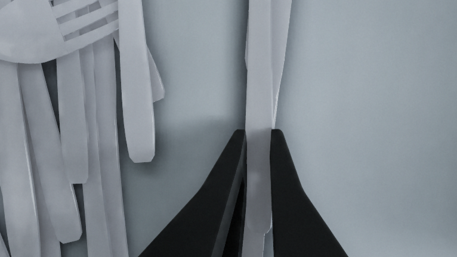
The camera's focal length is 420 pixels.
Tell me the sideways offset of the white plastic fork at (21, 20) relative to the end effector.
left: 0.083 metres
Is the white plastic fork at (21, 20) beyond where the jaws end up after a 0.08 metres advance along their pointing direction?
no
